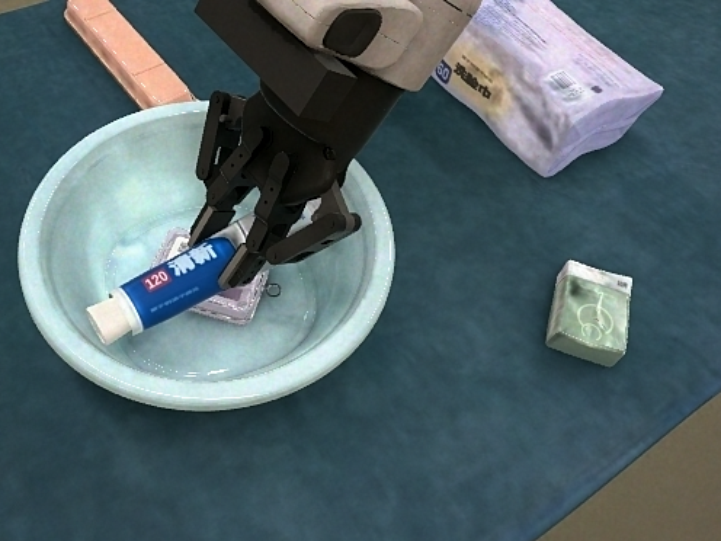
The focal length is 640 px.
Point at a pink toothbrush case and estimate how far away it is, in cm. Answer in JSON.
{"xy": [89, 18], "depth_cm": 65.0}
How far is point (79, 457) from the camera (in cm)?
44.1
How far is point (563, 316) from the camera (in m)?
0.49
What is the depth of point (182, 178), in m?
0.54
